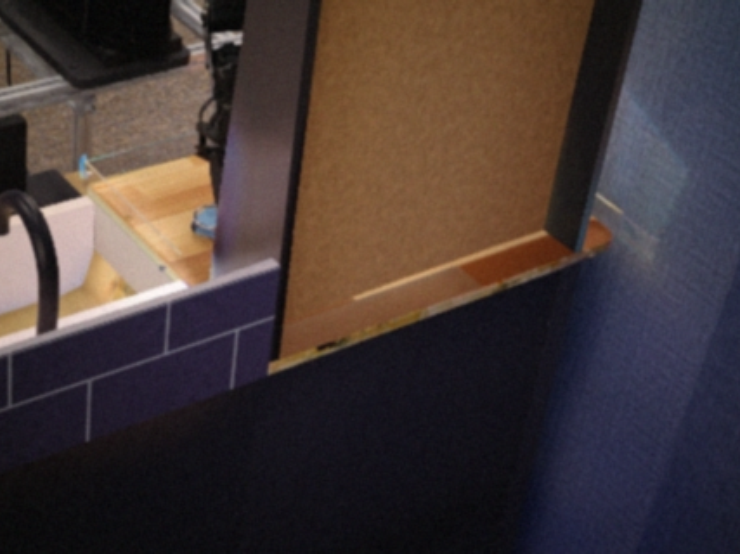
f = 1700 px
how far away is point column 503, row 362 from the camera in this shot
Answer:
1.57 m
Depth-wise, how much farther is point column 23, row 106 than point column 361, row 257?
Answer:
0.23 m
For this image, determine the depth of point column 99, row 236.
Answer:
1.53 m
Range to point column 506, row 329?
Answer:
1.55 m
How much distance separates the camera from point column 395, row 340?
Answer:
1.45 m
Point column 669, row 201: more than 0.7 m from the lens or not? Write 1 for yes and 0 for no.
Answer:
1
